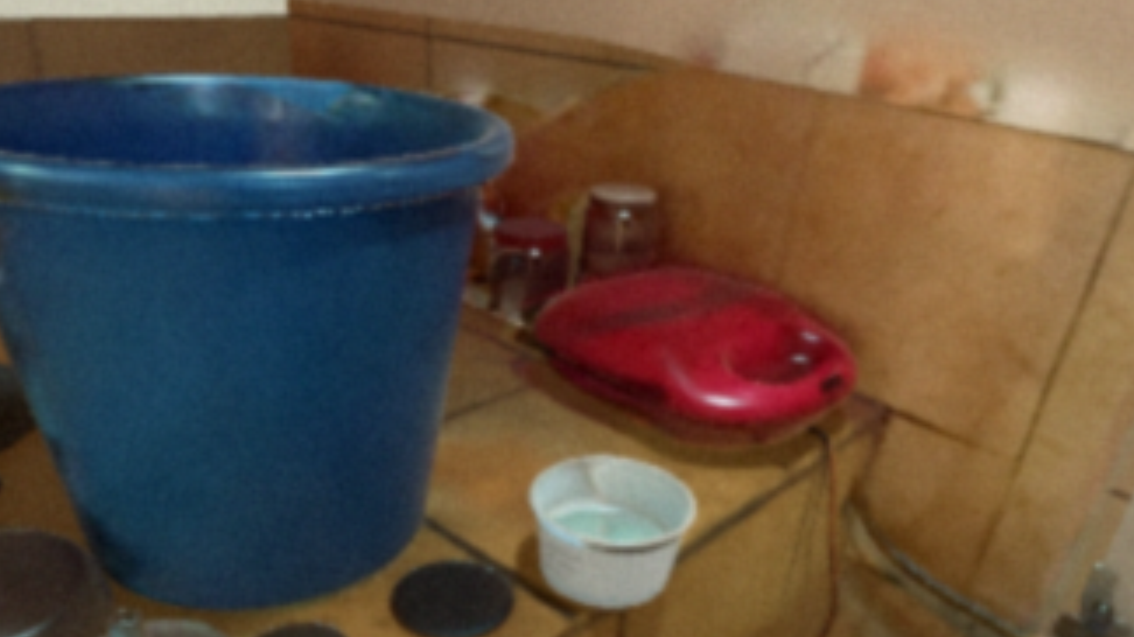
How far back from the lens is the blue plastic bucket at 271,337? 416 millimeters
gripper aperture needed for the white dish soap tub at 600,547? 86 millimeters
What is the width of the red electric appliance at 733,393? 249 millimeters
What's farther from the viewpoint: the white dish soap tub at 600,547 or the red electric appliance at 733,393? the red electric appliance
